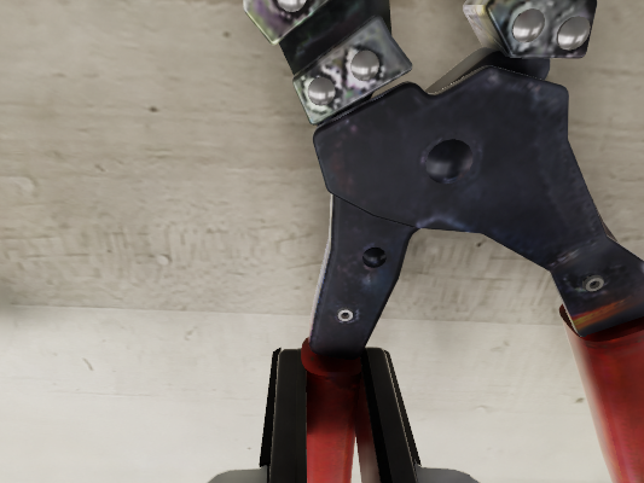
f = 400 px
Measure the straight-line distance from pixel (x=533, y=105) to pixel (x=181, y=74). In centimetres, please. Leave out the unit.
7

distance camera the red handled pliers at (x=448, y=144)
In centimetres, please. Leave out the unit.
6

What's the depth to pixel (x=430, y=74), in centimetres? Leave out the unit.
9

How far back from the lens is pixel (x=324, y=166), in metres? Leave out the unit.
0.06

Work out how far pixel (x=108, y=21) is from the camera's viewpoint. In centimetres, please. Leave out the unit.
8

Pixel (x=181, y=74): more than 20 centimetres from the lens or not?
no

